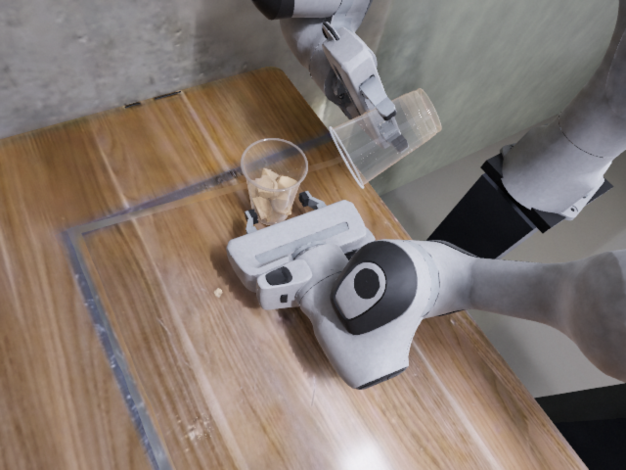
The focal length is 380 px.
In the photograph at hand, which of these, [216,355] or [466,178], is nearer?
[216,355]

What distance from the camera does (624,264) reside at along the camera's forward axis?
0.879 ft

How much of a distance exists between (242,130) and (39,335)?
45.3 centimetres

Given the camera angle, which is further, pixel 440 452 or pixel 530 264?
pixel 440 452

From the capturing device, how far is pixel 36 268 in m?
0.54

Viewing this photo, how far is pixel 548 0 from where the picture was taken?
119.6cm

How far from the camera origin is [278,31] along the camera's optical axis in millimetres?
758

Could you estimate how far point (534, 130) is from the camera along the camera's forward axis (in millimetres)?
681

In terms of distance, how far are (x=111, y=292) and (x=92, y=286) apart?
2.9 centimetres

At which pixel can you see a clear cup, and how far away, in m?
[370, 138], 0.468 m

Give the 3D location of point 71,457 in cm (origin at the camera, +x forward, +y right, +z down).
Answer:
(44.4, -28.1, 25.9)

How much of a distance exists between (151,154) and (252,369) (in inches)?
16.03

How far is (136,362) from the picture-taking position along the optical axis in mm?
501

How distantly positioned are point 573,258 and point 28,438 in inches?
80.29

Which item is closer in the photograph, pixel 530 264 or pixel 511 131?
pixel 530 264

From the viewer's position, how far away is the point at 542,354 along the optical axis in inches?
59.80

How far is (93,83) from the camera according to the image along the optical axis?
64.5 centimetres

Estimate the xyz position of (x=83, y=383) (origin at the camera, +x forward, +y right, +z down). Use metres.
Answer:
(0.481, -0.290, 0.187)
